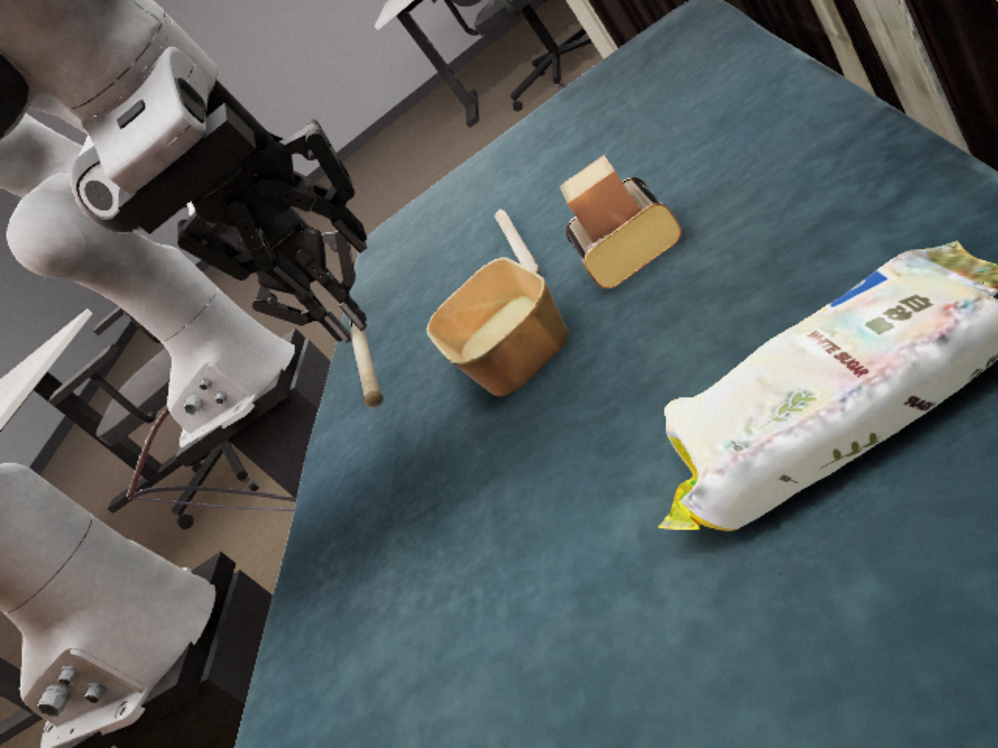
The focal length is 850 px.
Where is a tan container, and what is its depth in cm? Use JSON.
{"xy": [474, 328], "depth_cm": 92.0}
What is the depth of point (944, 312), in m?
0.462
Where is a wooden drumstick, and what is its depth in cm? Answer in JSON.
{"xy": [360, 352], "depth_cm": 86.3}
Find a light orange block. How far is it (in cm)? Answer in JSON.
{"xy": [594, 189], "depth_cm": 77.7}
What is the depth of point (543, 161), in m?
1.221
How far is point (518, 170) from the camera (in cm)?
126.2
